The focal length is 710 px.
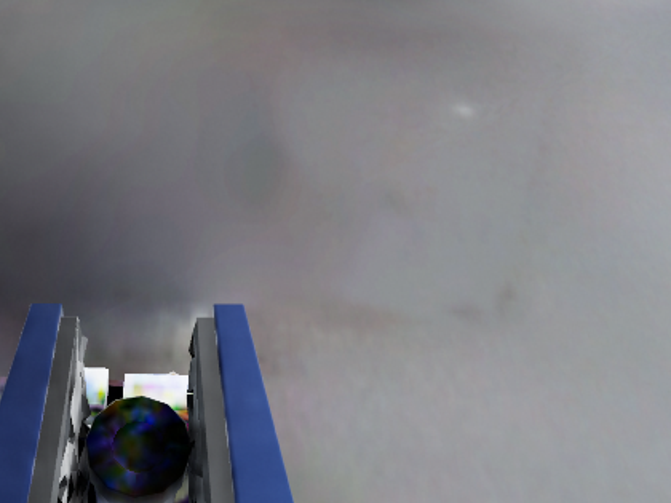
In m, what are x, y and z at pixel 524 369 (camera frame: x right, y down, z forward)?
(0.032, 0.022, 0.141)

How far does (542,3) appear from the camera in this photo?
0.214m

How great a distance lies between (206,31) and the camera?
0.605 ft

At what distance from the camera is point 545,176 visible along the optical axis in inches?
6.83

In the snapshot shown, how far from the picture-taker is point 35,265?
0.433 feet

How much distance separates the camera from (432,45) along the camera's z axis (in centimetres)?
19.6

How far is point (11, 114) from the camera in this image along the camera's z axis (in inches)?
6.09

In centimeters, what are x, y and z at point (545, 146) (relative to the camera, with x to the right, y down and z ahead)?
(4.5, -2.3, 18.0)

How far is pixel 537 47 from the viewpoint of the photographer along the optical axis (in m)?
0.202

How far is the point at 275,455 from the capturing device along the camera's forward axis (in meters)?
0.065

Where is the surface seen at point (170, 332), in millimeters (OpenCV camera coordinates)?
(-31, 15, 130)

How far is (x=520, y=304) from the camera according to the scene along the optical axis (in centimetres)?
15.0
